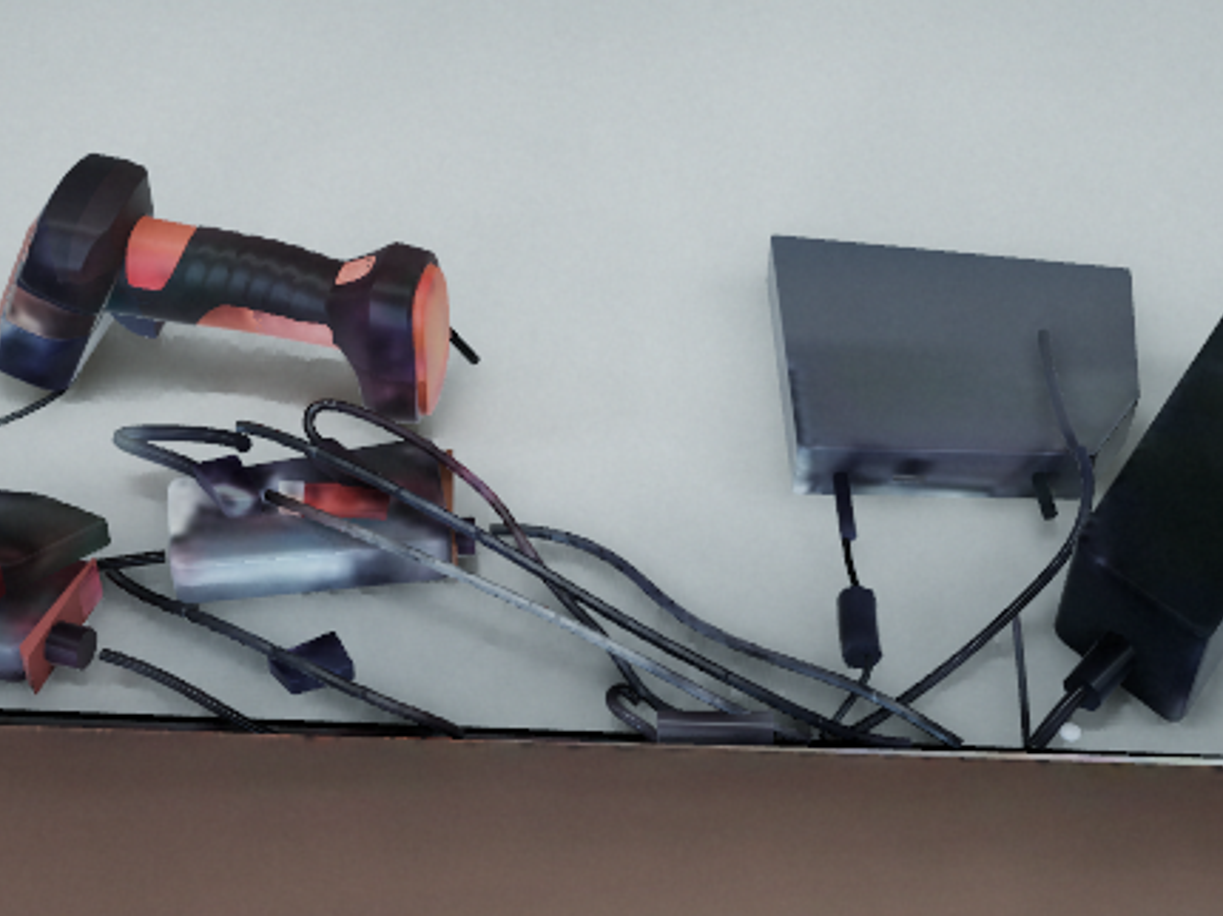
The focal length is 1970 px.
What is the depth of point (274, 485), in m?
0.784
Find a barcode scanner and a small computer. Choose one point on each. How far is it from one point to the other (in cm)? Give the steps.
Barcode scanner: pixel (112, 263), depth ≈ 80.2 cm
Small computer: pixel (894, 393), depth ≈ 84.4 cm
Difference across the image ≈ 32.6 cm
Depth difference = 84.4 - 80.2 = 4.2 cm
Distance = sqrt(difference across the image^2 + depth difference^2) = sqrt(32.6^2 + 4.2^2) = 32.9 cm
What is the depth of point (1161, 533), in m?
0.755
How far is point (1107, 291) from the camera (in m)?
0.908
